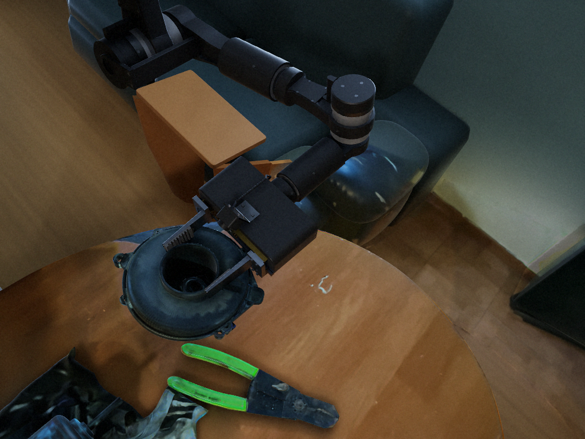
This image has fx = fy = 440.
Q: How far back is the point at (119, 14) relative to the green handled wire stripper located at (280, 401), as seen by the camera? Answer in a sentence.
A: The range offset of the point at (119, 14) beyond the green handled wire stripper located at (280, 401) is 1.285 metres.
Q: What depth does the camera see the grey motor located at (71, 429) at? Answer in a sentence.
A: The camera sees the grey motor located at (71, 429) at a depth of 0.434 metres.
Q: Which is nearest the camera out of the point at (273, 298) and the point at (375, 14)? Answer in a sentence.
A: Between the point at (273, 298) and the point at (375, 14), the one that comes first in depth is the point at (273, 298).
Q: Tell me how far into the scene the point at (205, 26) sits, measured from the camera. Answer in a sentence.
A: Looking through the camera, the point at (205, 26) is about 0.686 metres away.
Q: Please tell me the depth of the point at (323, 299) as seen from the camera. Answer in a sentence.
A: From the look of it, the point at (323, 299) is 0.668 metres from the camera.
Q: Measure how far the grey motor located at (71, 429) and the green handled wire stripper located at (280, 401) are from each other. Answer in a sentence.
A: The distance separating the grey motor located at (71, 429) and the green handled wire stripper located at (280, 401) is roughly 0.243 metres.
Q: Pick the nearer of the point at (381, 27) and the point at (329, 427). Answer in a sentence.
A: The nearer to the camera, of the point at (381, 27) and the point at (329, 427), is the point at (329, 427).
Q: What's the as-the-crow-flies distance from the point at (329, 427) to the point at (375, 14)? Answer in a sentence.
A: The real-world distance between the point at (329, 427) and the point at (375, 14) is approximately 1.360 metres.
